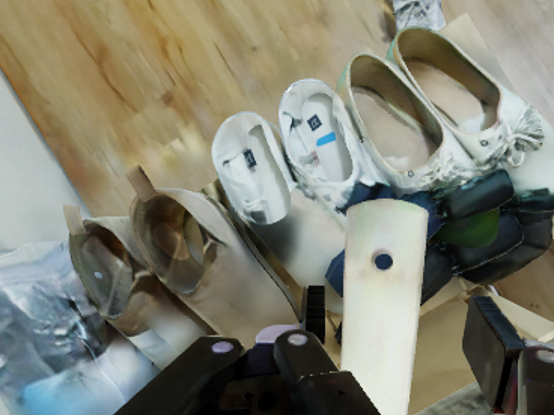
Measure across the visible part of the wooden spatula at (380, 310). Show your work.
Physical size ~ 2.5 cm
Opposite edges: (343, 307), (418, 314)
Size in pixels = sqrt((418 - 343)**2 + (314 - 307)**2) = 75 px
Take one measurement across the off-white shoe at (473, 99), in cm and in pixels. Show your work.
Physical size ~ 22.5 cm
Opposite edges: (414, 25), (550, 195)
Size in pixels = sqrt((550 - 414)**2 + (195 - 25)**2) = 218 px
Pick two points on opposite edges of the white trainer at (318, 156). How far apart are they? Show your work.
Physical size ~ 7.3 cm
Opposite edges: (296, 170), (353, 136)
Size in pixels = sqrt((353 - 296)**2 + (170 - 136)**2) = 66 px
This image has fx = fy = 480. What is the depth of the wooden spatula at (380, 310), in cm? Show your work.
Distance = focal length * physical size / size in pixels = 480 * 2.5 / 75 = 16.0 cm
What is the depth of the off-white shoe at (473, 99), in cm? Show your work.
Distance = focal length * physical size / size in pixels = 480 * 22.5 / 218 = 49.5 cm
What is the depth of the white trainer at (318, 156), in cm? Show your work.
Distance = focal length * physical size / size in pixels = 480 * 7.3 / 66 = 53.1 cm
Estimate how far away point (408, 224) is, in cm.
15.6
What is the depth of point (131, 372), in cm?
48.1
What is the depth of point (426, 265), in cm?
51.4
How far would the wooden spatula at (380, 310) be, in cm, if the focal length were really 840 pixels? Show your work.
Distance = focal length * physical size / size in pixels = 840 * 2.5 / 75 = 28.0 cm
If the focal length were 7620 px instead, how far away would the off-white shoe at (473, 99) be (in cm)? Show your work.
Distance = focal length * physical size / size in pixels = 7620 * 22.5 / 218 = 786.5 cm
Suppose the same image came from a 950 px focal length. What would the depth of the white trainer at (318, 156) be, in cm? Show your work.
Distance = focal length * physical size / size in pixels = 950 * 7.3 / 66 = 105.1 cm
